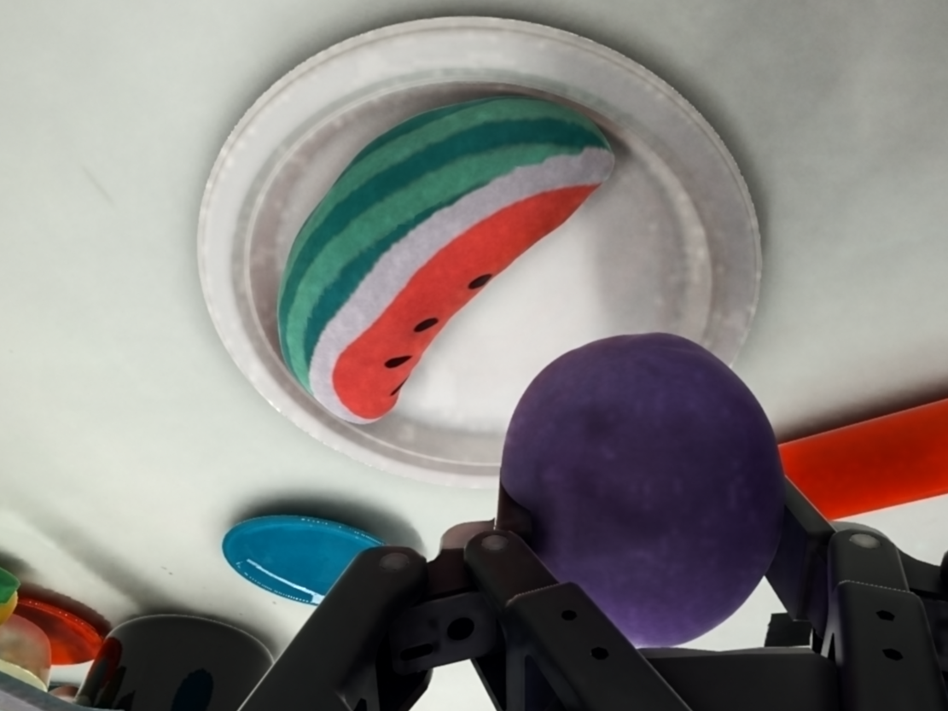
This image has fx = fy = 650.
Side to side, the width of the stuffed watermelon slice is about 0.048 meters.
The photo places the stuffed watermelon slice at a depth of 0.161 meters.
